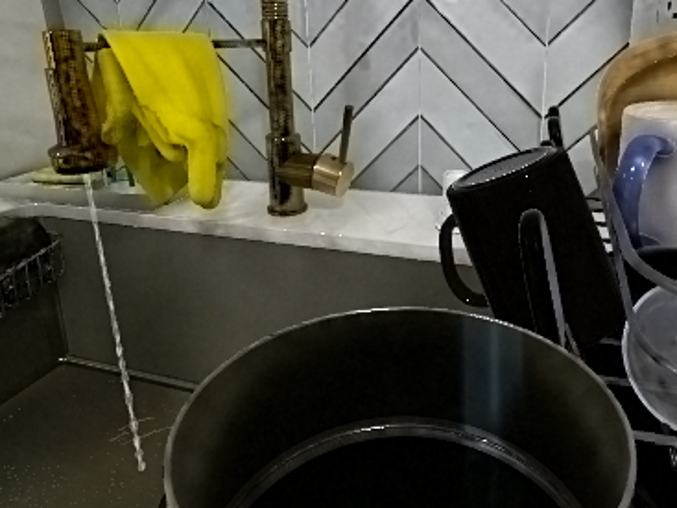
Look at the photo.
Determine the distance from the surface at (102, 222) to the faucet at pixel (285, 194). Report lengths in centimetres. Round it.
Around 25 centimetres, point to point.
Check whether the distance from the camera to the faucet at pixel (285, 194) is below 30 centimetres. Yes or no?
no
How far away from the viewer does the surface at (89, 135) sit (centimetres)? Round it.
Somewhere near 45 centimetres.
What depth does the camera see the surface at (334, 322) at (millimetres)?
Its depth is about 114 millimetres.
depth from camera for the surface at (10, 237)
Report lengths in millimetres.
That's 657 millimetres.
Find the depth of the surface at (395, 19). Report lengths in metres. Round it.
Its depth is about 0.56 metres.
